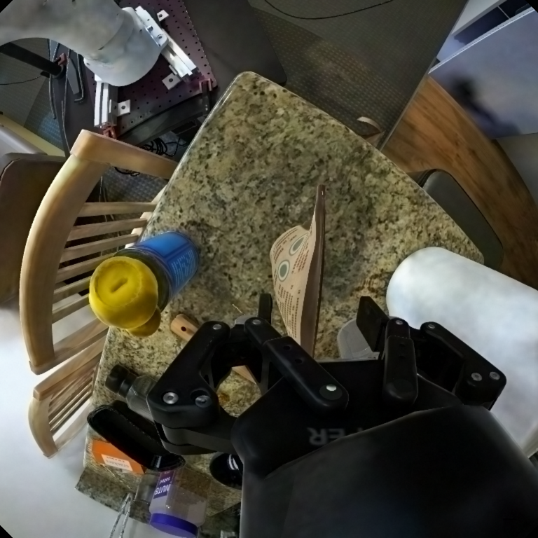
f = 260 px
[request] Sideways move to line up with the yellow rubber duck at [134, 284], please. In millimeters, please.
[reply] Left 138 millimeters.
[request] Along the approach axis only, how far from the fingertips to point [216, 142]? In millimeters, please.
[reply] 170 millimeters.
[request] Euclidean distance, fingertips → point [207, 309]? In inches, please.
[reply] 8.7 inches.
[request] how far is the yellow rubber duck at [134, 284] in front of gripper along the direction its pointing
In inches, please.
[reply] 0.6 inches.
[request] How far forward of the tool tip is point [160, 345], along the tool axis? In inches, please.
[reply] 6.4 inches.
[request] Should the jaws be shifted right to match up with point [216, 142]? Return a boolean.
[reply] False
